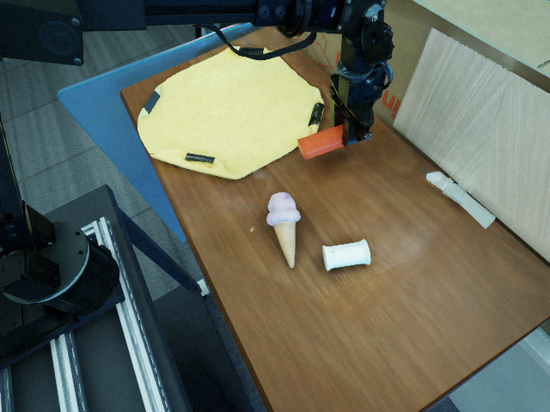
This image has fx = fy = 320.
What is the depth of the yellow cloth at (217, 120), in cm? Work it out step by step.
True size ≈ 28.8 cm
Edges: (152, 156), (300, 76)
Apparent size = √((300 − 152)² + (156 − 76)²) = 168 px
Depth = focal length × true size ÷ apparent size = 320 × 28.8 ÷ 168 = 54.9 cm
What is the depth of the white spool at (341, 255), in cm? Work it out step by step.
True size ≈ 5.1 cm
Edges: (324, 258), (369, 251)
Apparent size = √((369 − 324)² + (258 − 251)²) = 46 px
Depth = focal length × true size ÷ apparent size = 320 × 5.1 ÷ 46 = 35.5 cm
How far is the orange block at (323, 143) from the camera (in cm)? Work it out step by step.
True size ≈ 3.0 cm
Edges: (319, 132), (326, 152)
Apparent size = √((326 − 319)² + (152 − 132)²) = 21 px
Depth = focal length × true size ÷ apparent size = 320 × 3.0 ÷ 21 = 45.7 cm
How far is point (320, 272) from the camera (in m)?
0.38
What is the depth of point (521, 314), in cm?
33.6
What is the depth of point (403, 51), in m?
0.41
